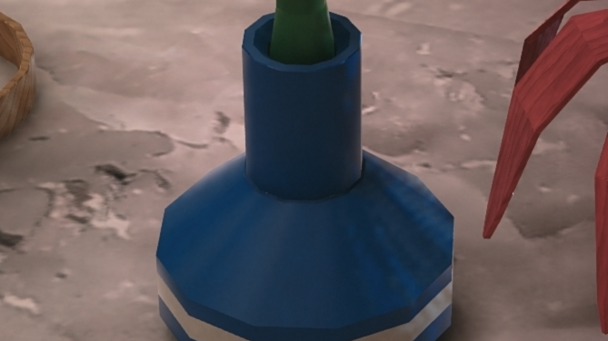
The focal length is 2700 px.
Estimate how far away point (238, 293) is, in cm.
74.4
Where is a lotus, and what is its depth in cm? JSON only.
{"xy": [586, 43], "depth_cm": 72.1}
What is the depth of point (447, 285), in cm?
76.2
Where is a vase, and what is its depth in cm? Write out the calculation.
Pixel: (317, 269)
Edge pixels: (172, 201), (440, 201)
Size in the image = 440 - 172 = 268 px
Physical size ≈ 7.7 cm
Distance from the camera = focal length × physical size / size in the image = 2700 × 7.7 / 268 = 77.6 cm
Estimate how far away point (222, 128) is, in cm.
86.8
